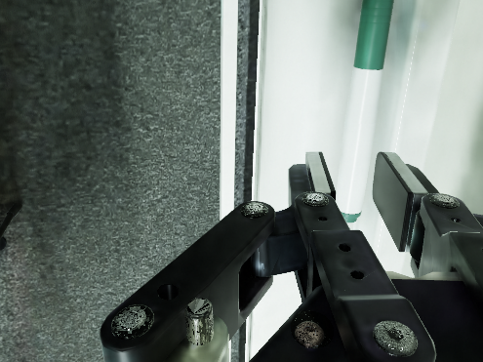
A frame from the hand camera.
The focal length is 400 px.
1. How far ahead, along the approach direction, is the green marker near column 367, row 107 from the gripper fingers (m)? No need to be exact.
0.07 m
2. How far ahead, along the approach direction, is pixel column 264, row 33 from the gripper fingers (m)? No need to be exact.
0.06 m
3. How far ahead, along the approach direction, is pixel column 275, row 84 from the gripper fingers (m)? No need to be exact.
0.07 m
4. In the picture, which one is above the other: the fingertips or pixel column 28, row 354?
the fingertips
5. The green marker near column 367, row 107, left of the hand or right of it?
right
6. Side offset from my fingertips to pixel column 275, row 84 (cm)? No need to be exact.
3 cm to the left
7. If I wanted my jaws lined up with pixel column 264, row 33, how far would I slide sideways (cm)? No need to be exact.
3 cm to the left
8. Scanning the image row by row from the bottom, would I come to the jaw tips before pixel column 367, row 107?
yes
